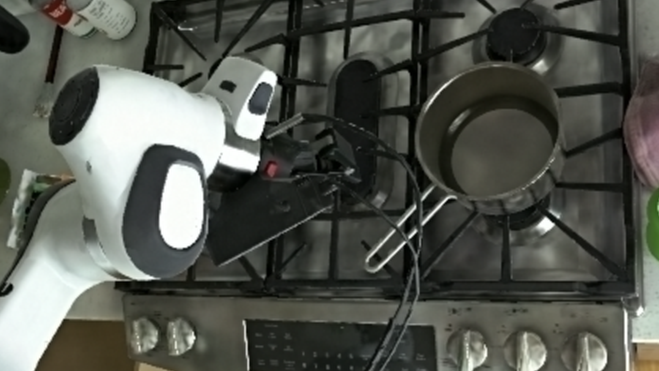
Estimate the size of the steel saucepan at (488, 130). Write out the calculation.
Physical span ≈ 18.4 cm
Endpoints: (482, 63), (497, 214)
Apparent span = √((497 - 482)² + (214 - 63)²) = 152 px
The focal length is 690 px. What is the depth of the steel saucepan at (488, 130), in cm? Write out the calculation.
Distance from the camera = focal length · physical span / apparent span = 690 · 18.4 / 152 = 83.5 cm
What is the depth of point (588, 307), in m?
0.822
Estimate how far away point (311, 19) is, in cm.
116.5
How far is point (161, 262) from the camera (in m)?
0.561
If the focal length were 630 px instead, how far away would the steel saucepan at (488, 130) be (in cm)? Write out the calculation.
Distance from the camera = focal length · physical span / apparent span = 630 · 18.4 / 152 = 76.3 cm
